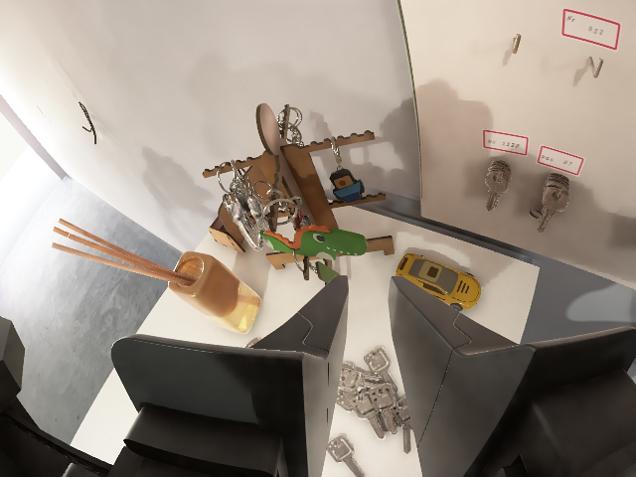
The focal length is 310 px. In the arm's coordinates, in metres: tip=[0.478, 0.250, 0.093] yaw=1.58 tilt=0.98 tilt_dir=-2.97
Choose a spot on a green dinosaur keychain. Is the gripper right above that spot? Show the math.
Green dinosaur keychain: at (316, 239)
Spot straight below the gripper: (395, 374)
Error right in the picture ≈ -0.042 m
Error up in the picture ≈ 0.070 m
Picture right, in the arm's axes = (cos(yaw), sin(yaw)) = (cos(1.58), sin(1.58)) = (-0.009, 1.000)
Picture up, in the arm's axes = (-sin(yaw), cos(yaw)) = (-1.000, -0.009)
Move = error right * picture right + error up * picture up = -0.042 * (-0.009, 1.000) + 0.070 * (-1.000, -0.009) = (-0.070, -0.043) m
Goal = tip + move = (0.478, 0.250) + (-0.070, -0.043) = (0.408, 0.207) m
Distance to move = sqrt((-0.070)^2 + (-0.043)^2) = 0.082 m
Lined up (within 0.02 m)? 0.082 >= 0.02, so no
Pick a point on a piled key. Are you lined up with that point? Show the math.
Piled key: at (348, 384)
Spot straight below the gripper: (395, 374)
Error right in the picture ≈ -0.042 m
Error up in the picture ≈ -0.009 m
Picture right, in the arm's axes = (cos(yaw), sin(yaw)) = (cos(1.58), sin(1.58)) = (-0.009, 1.000)
Picture up, in the arm's axes = (-sin(yaw), cos(yaw)) = (-1.000, -0.009)
Move = error right * picture right + error up * picture up = -0.042 * (-0.009, 1.000) + (-0.009) * (-1.000, -0.009) = (0.009, -0.042) m
Goal = tip + move = (0.478, 0.250) + (0.009, -0.042) = (0.487, 0.208) m
Distance to move = sqrt(0.009^2 + (-0.042)^2) = 0.043 m
Lined up (within 0.02 m)? 0.043 >= 0.02, so no
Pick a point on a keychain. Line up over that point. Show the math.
Keychain: at (344, 190)
Spot straight below the gripper: (395, 374)
Error right in the picture ≈ -0.026 m
Error up in the picture ≈ 0.121 m
Picture right, in the arm's axes = (cos(yaw), sin(yaw)) = (cos(1.58), sin(1.58)) = (-0.009, 1.000)
Picture up, in the arm's axes = (-sin(yaw), cos(yaw)) = (-1.000, -0.009)
Move = error right * picture right + error up * picture up = -0.026 * (-0.009, 1.000) + 0.121 * (-1.000, -0.009) = (-0.121, -0.027) m
Goal = tip + move = (0.478, 0.250) + (-0.121, -0.027) = (0.357, 0.223) m
Distance to move = sqrt((-0.121)^2 + (-0.027)^2) = 0.124 m
Lined up to begin with (within 0.02 m)? 0.124 >= 0.02, so no
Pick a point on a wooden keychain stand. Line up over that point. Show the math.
Wooden keychain stand: at (284, 171)
Spot straight below the gripper: (395, 374)
Error right in the picture ≈ -0.059 m
Error up in the picture ≈ 0.111 m
Picture right, in the arm's axes = (cos(yaw), sin(yaw)) = (cos(1.58), sin(1.58)) = (-0.009, 1.000)
Picture up, in the arm's axes = (-sin(yaw), cos(yaw)) = (-1.000, -0.009)
Move = error right * picture right + error up * picture up = -0.059 * (-0.009, 1.000) + 0.111 * (-1.000, -0.009) = (-0.110, -0.060) m
Goal = tip + move = (0.478, 0.250) + (-0.110, -0.060) = (0.368, 0.190) m
Distance to move = sqrt((-0.110)^2 + (-0.060)^2) = 0.125 m
Lined up to begin with (within 0.02 m)? 0.125 >= 0.02, so no
